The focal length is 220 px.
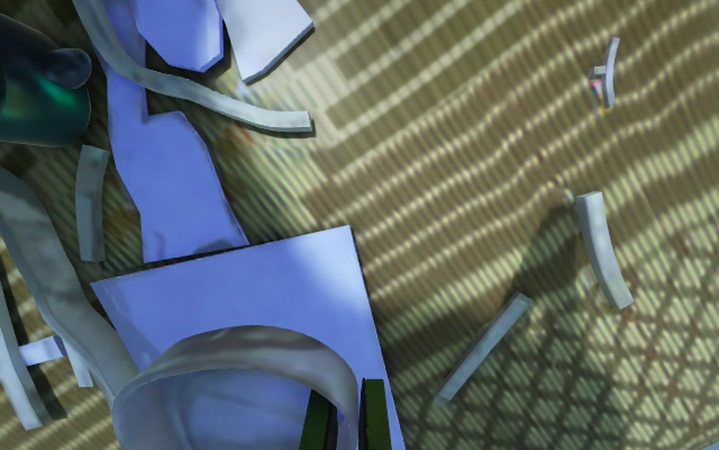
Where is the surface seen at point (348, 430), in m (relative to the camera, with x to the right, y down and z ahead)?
(-0.004, 0.077, 0.081)

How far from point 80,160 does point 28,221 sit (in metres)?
0.047

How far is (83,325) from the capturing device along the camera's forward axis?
135 mm

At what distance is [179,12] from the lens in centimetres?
11.1

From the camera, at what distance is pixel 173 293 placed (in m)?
0.135

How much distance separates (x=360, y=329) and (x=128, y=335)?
150 millimetres

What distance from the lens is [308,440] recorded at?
0.209 feet

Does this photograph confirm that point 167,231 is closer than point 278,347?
No

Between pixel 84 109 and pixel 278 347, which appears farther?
pixel 84 109

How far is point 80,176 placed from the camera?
0.127 m

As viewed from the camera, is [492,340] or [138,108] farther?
[492,340]

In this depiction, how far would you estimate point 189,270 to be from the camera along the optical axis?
0.436 ft

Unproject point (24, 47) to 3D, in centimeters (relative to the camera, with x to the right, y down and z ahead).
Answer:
(-15.5, -8.2, 10.0)

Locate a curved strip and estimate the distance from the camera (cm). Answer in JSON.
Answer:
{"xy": [229, 106], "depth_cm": 11.6}

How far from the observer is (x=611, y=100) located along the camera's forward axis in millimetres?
122

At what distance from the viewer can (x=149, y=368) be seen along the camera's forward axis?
0.073m

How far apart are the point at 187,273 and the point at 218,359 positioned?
89 mm

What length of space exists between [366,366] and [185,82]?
0.198 m
